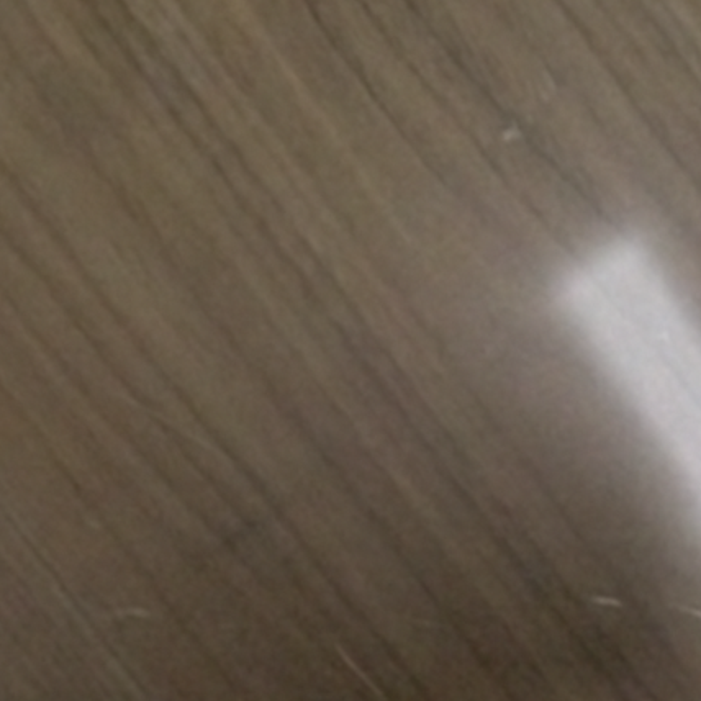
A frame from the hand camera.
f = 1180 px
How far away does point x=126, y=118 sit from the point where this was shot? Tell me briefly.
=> Around 243 mm.
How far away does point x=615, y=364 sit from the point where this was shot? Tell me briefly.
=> Around 230 mm.
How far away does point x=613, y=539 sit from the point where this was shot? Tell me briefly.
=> Around 228 mm.
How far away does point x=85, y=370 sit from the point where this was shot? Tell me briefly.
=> Around 241 mm.
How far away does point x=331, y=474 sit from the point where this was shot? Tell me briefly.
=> Around 234 mm.
